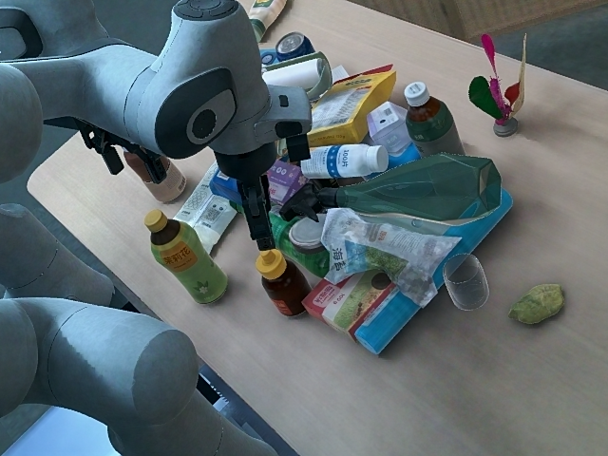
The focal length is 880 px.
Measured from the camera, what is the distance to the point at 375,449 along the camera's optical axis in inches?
43.38

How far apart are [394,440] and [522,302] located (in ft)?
0.782

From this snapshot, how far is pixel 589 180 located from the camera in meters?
1.231

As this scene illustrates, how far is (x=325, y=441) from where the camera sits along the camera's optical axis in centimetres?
113.9

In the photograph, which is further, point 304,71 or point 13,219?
point 304,71

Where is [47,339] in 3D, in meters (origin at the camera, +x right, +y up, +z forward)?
(-0.255, -0.111, 0.877)

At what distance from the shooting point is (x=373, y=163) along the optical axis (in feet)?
4.173

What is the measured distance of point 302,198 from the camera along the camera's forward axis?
1324 mm

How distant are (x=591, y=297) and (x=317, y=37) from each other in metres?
0.832

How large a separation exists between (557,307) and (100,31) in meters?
0.676

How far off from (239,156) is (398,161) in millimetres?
342

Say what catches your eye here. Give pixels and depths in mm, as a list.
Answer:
- dark green translucent bottle (463,188): 1150 mm
- clear cup (472,294): 1140 mm

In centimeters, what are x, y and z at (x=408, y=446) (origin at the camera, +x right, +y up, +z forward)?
(12.8, -26.9, 108.7)

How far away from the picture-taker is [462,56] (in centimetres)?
150.8

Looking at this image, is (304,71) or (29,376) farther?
(304,71)

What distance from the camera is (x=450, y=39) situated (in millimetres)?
1549

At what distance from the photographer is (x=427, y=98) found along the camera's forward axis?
3.876 ft

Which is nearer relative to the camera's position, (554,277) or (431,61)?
(554,277)
